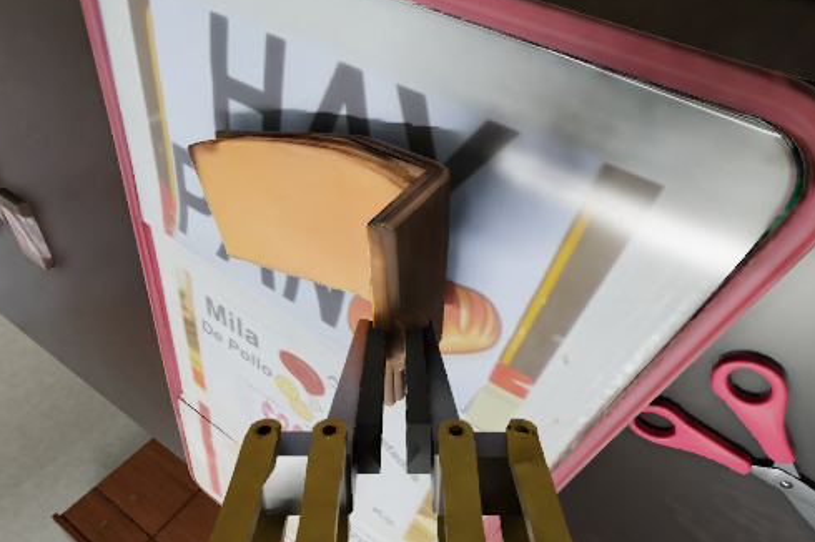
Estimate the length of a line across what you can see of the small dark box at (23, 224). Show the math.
Physical size ~ 11.9 cm
Edge pixels: (7, 189), (45, 269)
Size in the image = sqrt((45 - 7)**2 + (269 - 189)**2) = 89 px
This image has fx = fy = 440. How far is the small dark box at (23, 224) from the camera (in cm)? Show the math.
Depth = focal length * physical size / size in the image = 440 * 11.9 / 89 = 58.8 cm
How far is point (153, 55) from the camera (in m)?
0.31
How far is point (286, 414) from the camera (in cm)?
47.9
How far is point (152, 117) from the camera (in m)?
0.35
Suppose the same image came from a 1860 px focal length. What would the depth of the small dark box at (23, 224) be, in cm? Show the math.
Depth = focal length * physical size / size in the image = 1860 * 11.9 / 89 = 248.7 cm
